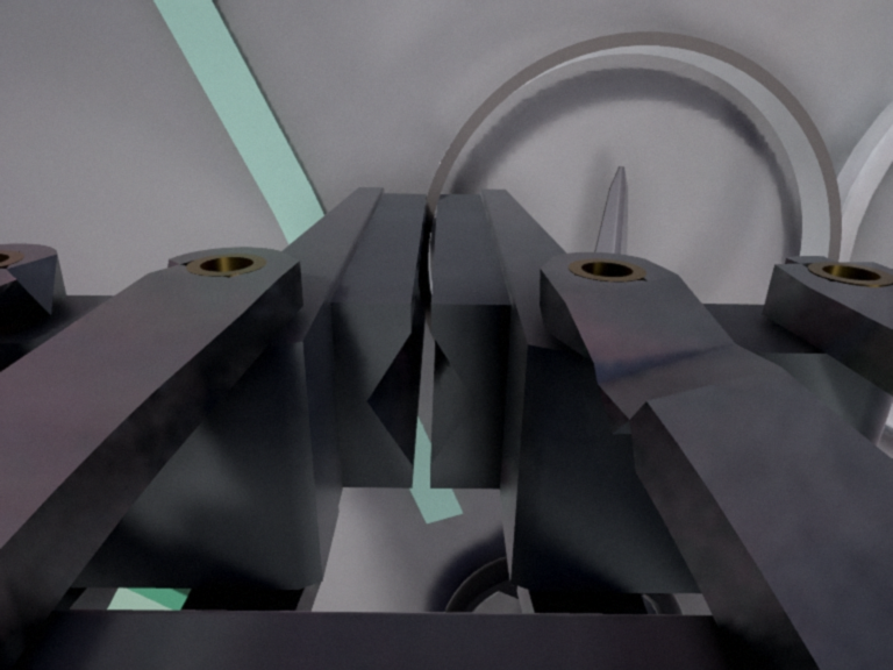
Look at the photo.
Q1. The light green paper strip at x=220, y=58: lateral and vertical shift needed to align the TCP?
A) right 1.5 inches, down 1.3 inches B) right 1.5 inches, up 1.3 inches C) left 1.5 inches, up 1.3 inches D) left 1.5 inches, down 1.3 inches
A1. C) left 1.5 inches, up 1.3 inches

Q2. How far does the light green paper strip at x=220, y=58 lie from the point of view of this shot?
A) 17.5 inches B) 6.9 inches C) 11.0 inches D) 4.3 inches
A2. D) 4.3 inches

